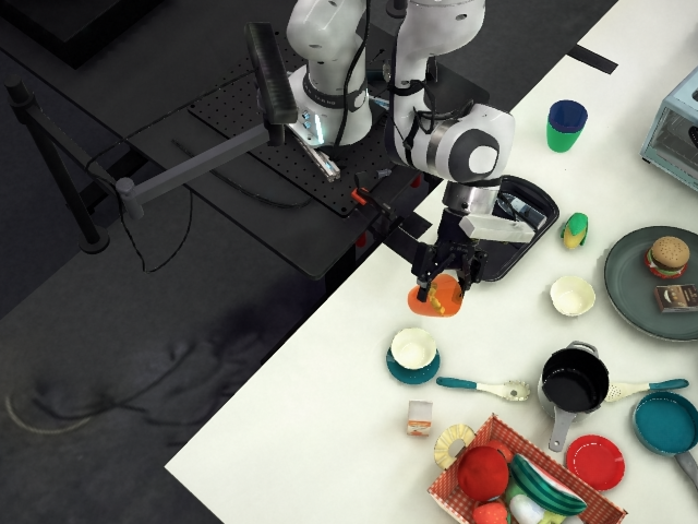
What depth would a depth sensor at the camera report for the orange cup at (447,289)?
5.1 ft
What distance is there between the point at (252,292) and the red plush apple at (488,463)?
4.3 ft
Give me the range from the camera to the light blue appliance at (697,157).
5.5 ft
